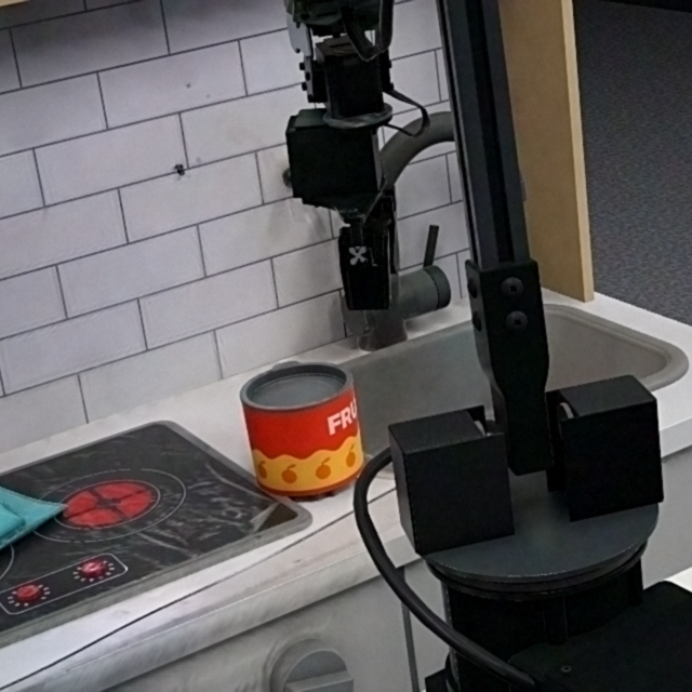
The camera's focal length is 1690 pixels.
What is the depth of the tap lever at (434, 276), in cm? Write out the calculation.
Real size ≈ 5.1 cm
Edges: (427, 237), (441, 309)
Apparent size = √((441 − 427)² + (309 − 237)²) = 73 px
Depth = focal length × real size ÷ apparent size = 1690 × 5.1 ÷ 73 = 118.1 cm
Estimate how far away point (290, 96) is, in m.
1.118
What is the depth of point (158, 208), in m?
1.087
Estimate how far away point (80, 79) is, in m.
1.036
